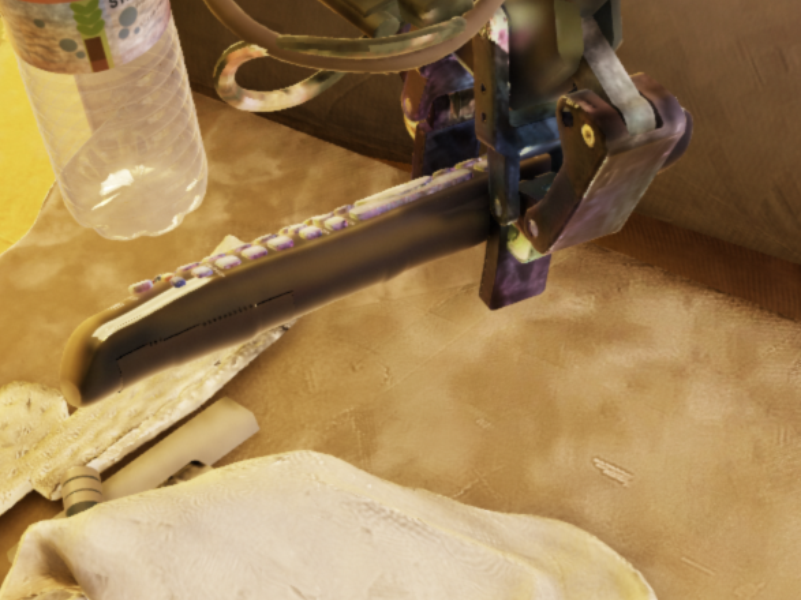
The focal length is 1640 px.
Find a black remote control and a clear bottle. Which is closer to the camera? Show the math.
Black remote control: at (381, 237), depth ≈ 47.9 cm
Clear bottle: at (124, 113), depth ≈ 62.1 cm
Depths: 47.9 < 62.1
Answer: black remote control
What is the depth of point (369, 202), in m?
0.49
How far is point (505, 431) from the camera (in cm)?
60.8
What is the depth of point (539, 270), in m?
0.52
